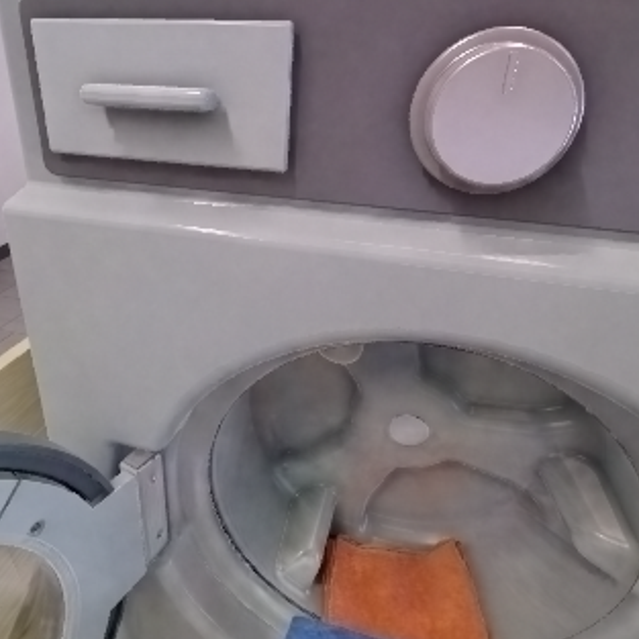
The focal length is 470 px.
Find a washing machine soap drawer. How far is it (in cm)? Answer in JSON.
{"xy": [105, 64], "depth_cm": 17.3}
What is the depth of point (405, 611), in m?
0.302
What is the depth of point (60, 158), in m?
0.199
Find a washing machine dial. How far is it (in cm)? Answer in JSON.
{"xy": [515, 101], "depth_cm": 13.1}
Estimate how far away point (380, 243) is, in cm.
16.5
